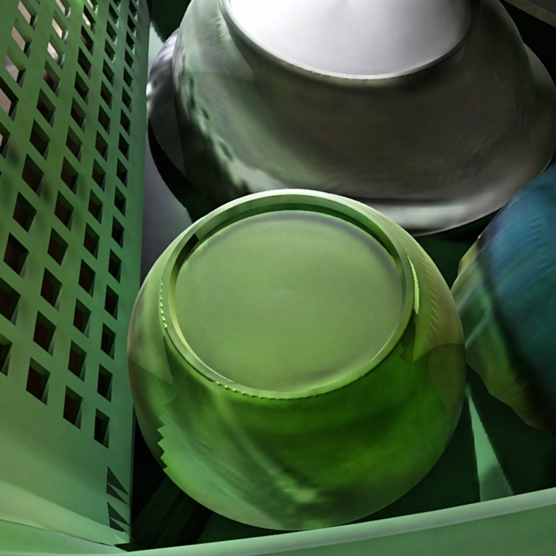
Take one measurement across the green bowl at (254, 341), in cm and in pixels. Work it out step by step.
Real size ~ 7.3 cm
Edge pixels: (131, 392), (462, 326)
Size in the image = sqrt((462 - 131)**2 + (392 - 326)**2) = 338 px
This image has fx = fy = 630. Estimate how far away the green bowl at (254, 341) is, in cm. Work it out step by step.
Depth = focal length * real size / size in the image = 630 * 7.3 / 338 = 13.6 cm
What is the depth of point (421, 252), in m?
0.146
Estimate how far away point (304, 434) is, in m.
0.119
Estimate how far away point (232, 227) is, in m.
0.145
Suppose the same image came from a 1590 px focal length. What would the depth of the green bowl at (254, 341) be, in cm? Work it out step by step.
Depth = focal length * real size / size in the image = 1590 * 7.3 / 338 = 34.3 cm
